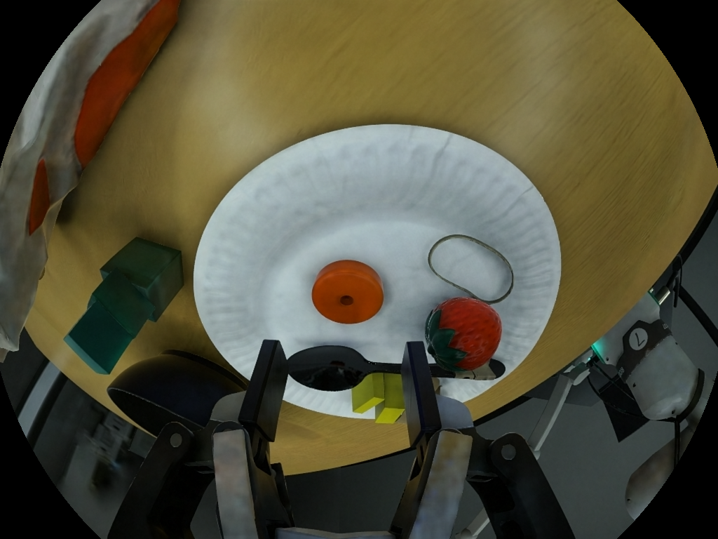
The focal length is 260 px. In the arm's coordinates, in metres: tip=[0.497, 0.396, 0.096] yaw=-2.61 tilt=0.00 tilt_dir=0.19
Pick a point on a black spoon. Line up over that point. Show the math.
Black spoon: at (354, 367)
Where the gripper would land: (347, 290)
Offset right in the image ≈ 0.004 m
Offset up in the image ≈ -0.045 m
Image right, in the arm's axes = (cos(yaw), sin(yaw)) = (cos(-2.61), sin(-2.61)) = (-0.862, -0.507)
Image up, in the arm's axes = (-sin(yaw), cos(yaw)) = (0.507, -0.862)
Move = offset right × image right + offset up × image up = 0.004 × (-0.862, -0.507) + (-0.045) × (0.507, -0.862) = (-0.026, 0.037) m
New position = tip + move = (0.497, 0.396) + (-0.026, 0.037) = (0.471, 0.433) m
Length of the move = √((-0.026)² + 0.037²) = 0.045 m
Lined up to begin with (within 0.02 m)? 0.045 ≥ 0.02, so no
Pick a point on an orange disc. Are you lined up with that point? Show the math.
Orange disc: at (334, 298)
Where the gripper would land: (347, 290)
Offset right in the image ≈ -0.005 m
Offset up in the image ≈ 0.003 m
Image right, in the arm's axes = (cos(yaw), sin(yaw)) = (cos(-2.61), sin(-2.61)) = (-0.862, -0.507)
Image up, in the arm's axes = (-sin(yaw), cos(yaw)) = (0.507, -0.862)
Move = offset right × image right + offset up × image up = -0.005 × (-0.862, -0.507) + 0.003 × (0.507, -0.862) = (0.006, 0.000) m
New position = tip + move = (0.497, 0.396) + (0.006, 0.000) = (0.503, 0.396) m
Length of the move = √(0.006² + 0.000²) = 0.006 m
Lined up (within 0.02 m)? 0.006 < 0.02, so yes
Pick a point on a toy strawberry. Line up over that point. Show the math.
Toy strawberry: at (475, 333)
Where the gripper would land: (347, 290)
Offset right in the image ≈ 0.062 m
Offset up in the image ≈ -0.001 m
Image right, in the arm's axes = (cos(yaw), sin(yaw)) = (cos(-2.61), sin(-2.61)) = (-0.862, -0.507)
Image up, in the arm's axes = (-sin(yaw), cos(yaw)) = (0.507, -0.862)
Move = offset right × image right + offset up × image up = 0.062 × (-0.862, -0.507) + (-0.001) × (0.507, -0.862) = (-0.054, -0.031) m
New position = tip + move = (0.497, 0.396) + (-0.054, -0.031) = (0.443, 0.365) m
Length of the move = √((-0.054)² + (-0.031)²) = 0.062 m
Lined up to begin with (within 0.02 m)? 0.062 ≥ 0.02, so no
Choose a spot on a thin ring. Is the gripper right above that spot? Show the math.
Thin ring: at (444, 238)
Where the gripper would land: (347, 290)
Offset right in the image ≈ 0.048 m
Offset up in the image ≈ 0.033 m
Image right, in the arm's axes = (cos(yaw), sin(yaw)) = (cos(-2.61), sin(-2.61)) = (-0.862, -0.507)
Image up, in the arm's axes = (-sin(yaw), cos(yaw)) = (0.507, -0.862)
Move = offset right × image right + offset up × image up = 0.048 × (-0.862, -0.507) + 0.033 × (0.507, -0.862) = (-0.025, -0.053) m
New position = tip + move = (0.497, 0.396) + (-0.025, -0.053) = (0.472, 0.343) m
Length of the move = √((-0.025)² + (-0.053)²) = 0.059 m
Lined up (within 0.02 m)? 0.059 ≥ 0.02, so no
